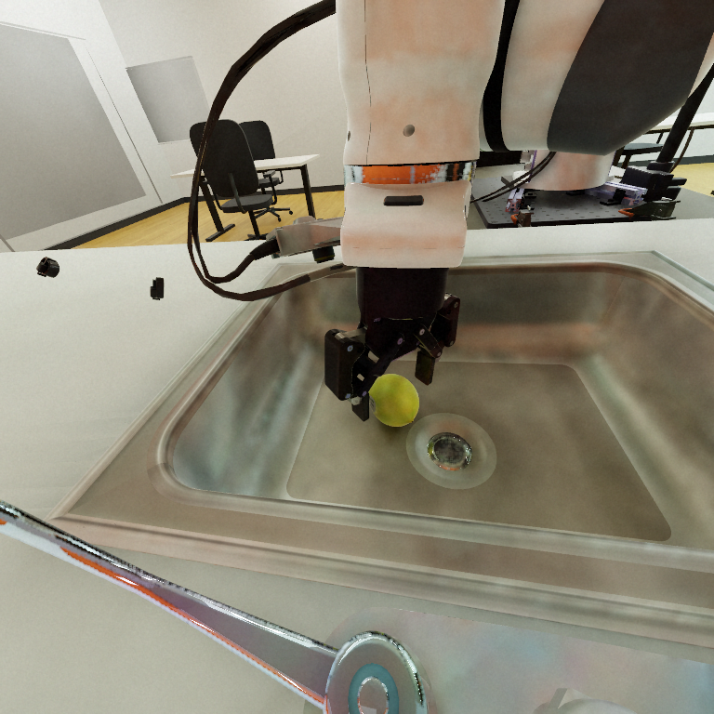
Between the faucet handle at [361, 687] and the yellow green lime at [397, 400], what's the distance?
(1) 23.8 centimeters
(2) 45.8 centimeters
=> 1
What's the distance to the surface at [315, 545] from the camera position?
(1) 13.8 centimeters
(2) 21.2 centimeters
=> 1
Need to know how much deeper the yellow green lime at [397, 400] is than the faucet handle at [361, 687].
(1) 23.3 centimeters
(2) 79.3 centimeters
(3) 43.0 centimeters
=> 1
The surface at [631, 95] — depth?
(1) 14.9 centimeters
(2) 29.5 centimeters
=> 1
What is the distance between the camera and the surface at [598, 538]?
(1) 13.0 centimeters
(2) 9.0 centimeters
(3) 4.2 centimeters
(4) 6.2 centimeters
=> 1
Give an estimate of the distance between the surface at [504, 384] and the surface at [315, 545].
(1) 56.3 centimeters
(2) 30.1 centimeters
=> 2
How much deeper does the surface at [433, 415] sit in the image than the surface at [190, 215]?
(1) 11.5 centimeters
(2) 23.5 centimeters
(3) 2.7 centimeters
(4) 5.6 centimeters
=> 1
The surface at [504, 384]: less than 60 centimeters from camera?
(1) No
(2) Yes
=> 2
